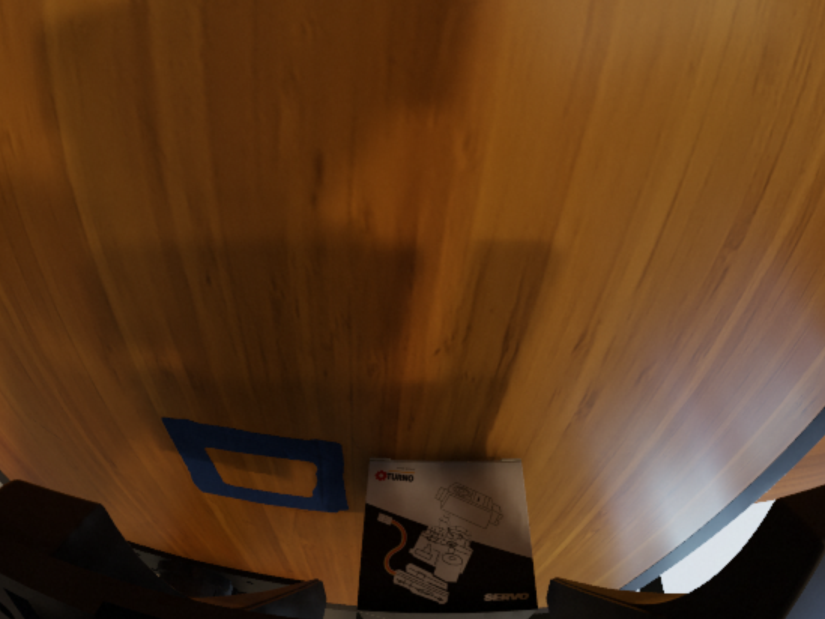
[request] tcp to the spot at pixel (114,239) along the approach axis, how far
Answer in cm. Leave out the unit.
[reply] 0.7
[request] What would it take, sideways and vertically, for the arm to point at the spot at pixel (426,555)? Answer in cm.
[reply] left: 0.3 and up: 0.8
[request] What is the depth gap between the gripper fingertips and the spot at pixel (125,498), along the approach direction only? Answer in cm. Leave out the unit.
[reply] 8.0
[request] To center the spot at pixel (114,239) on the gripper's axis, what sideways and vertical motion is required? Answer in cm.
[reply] left: 9.0 and up: 11.6
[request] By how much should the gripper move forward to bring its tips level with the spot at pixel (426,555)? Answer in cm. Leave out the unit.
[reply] 1.1
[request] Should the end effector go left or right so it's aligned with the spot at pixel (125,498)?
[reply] left
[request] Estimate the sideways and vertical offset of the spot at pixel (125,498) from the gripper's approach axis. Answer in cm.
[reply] left: 18.7 and down: 4.5
